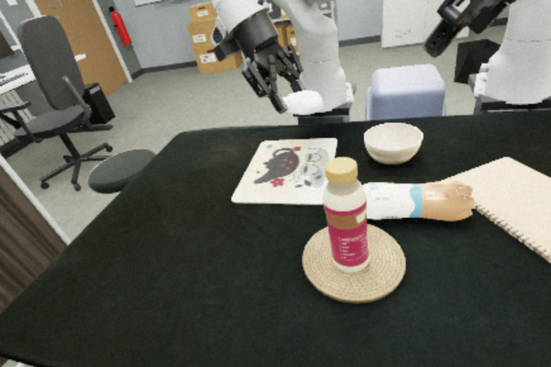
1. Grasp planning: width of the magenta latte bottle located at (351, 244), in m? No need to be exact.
0.05 m
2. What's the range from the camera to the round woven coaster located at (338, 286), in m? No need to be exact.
0.45 m
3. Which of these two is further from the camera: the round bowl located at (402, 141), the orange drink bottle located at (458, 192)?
The round bowl
